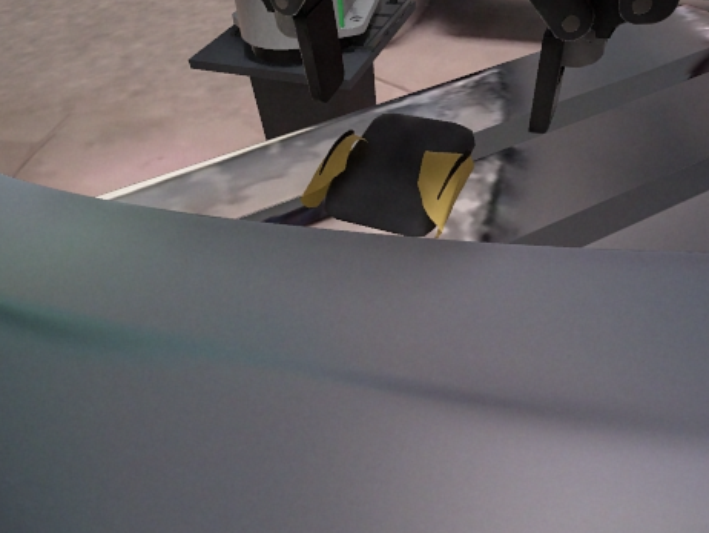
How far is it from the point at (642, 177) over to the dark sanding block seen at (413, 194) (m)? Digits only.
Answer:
0.105
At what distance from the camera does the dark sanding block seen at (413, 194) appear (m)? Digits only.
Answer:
0.205
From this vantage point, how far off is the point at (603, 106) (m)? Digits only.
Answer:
0.283
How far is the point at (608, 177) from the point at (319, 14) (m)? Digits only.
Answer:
0.143
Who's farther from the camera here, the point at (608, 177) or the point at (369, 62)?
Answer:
point at (369, 62)
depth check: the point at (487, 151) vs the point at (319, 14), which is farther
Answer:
point at (487, 151)
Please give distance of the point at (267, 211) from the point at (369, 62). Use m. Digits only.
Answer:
0.453
